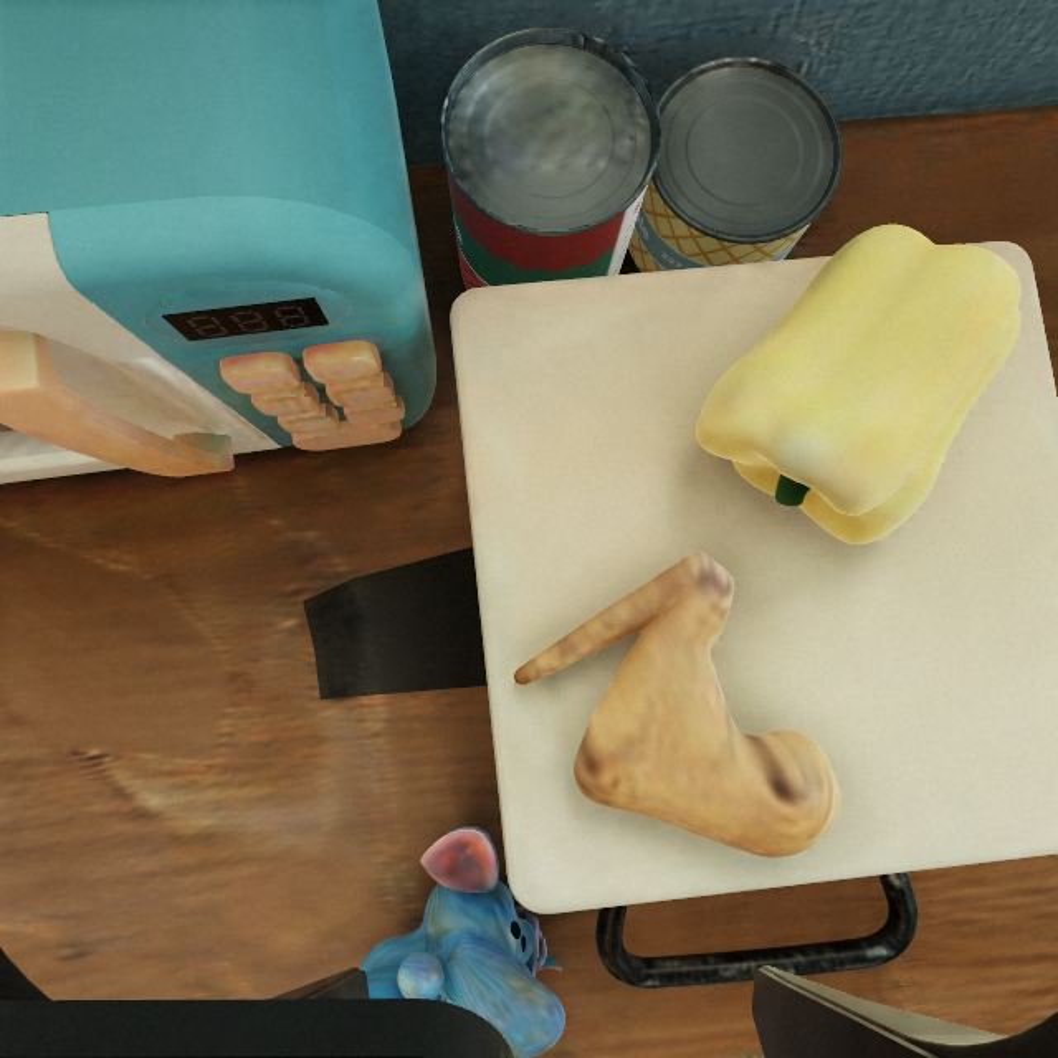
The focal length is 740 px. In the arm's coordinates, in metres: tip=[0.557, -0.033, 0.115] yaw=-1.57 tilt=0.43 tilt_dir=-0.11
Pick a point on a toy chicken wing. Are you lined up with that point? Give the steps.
Toy chicken wing: pixel (738, 777)
Where the gripper would land: (538, 812)
Error right in the image ≈ 0.037 m
Error up in the image ≈ 0.038 m
Image right, in the arm's axes = (cos(yaw), sin(yaw)) = (cos(-1.57), sin(-1.57)) = (0.001, -1.000)
Image up, in the arm's axes = (-sin(yaw), cos(yaw)) = (1.000, 0.001)
Move = error right × image right + error up × image up = 0.037 × (0.001, -1.000) + 0.038 × (1.000, 0.001) = (0.038, -0.037) m
New position = tip + move = (0.557, -0.033) + (0.038, -0.037) = (0.595, -0.070) m
Distance to move = √(0.038² + (-0.037)²) = 0.053 m
Lined up (within 0.02 m)? 0.053 ≥ 0.02, so no
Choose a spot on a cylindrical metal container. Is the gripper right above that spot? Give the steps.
Cylindrical metal container: pixel (582, 139)
Where the gripper would land: (538, 812)
Error right in the image ≈ 0.014 m
Error up in the image ≈ 0.208 m
Image right, in the arm's axes = (cos(yaw), sin(yaw)) = (cos(-1.57), sin(-1.57)) = (0.001, -1.000)
Image up, in the arm's axes = (-sin(yaw), cos(yaw)) = (1.000, 0.001)
Move = error right × image right + error up × image up = 0.014 × (0.001, -1.000) + 0.208 × (1.000, 0.001) = (0.208, -0.014) m
New position = tip + move = (0.557, -0.033) + (0.208, -0.014) = (0.765, -0.047) m
Distance to move = √(0.208² + (-0.014)²) = 0.208 m
Lined up (within 0.02 m)? 0.208 ≥ 0.02, so no
